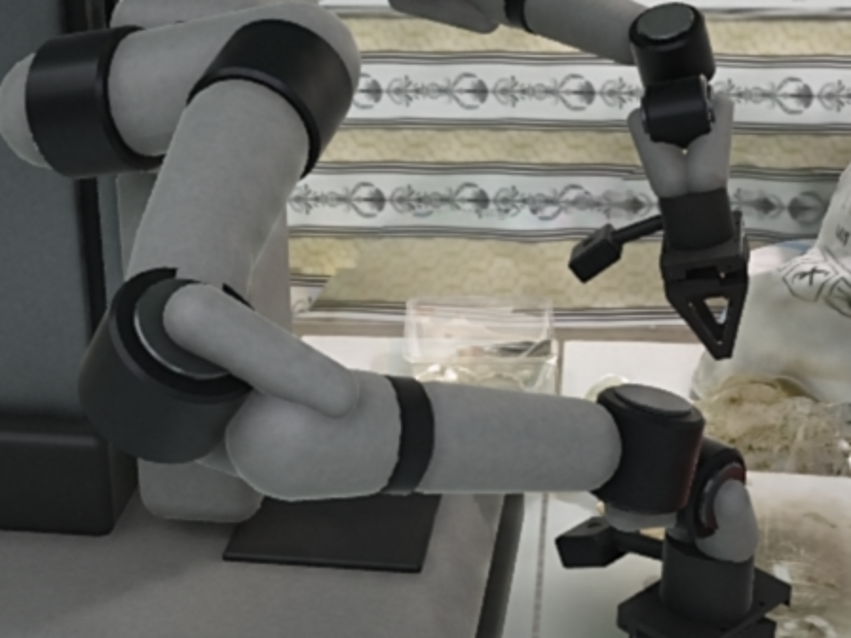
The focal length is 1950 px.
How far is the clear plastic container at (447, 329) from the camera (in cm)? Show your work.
True span: about 16.3 cm
Edges: (404, 329), (554, 329)
Span in the image = 554 - 404 = 150 px
Depth = focal length * true span / span in the image = 1950 * 16.3 / 150 = 211.9 cm
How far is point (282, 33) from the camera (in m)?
1.182
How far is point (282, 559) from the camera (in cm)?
143.6
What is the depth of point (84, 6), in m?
1.377
